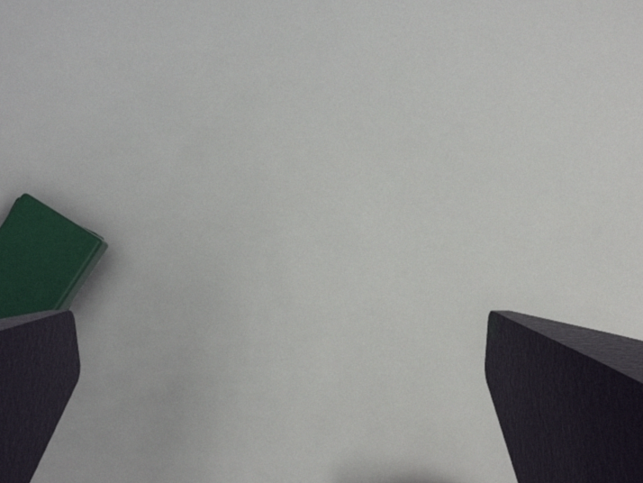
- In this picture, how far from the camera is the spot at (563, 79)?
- That's 19.6 cm.
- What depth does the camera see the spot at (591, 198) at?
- I'd say 19.1 cm.
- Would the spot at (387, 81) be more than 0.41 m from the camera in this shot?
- no
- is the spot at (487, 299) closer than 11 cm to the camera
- no
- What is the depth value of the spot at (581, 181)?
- It's roughly 19.2 cm from the lens.
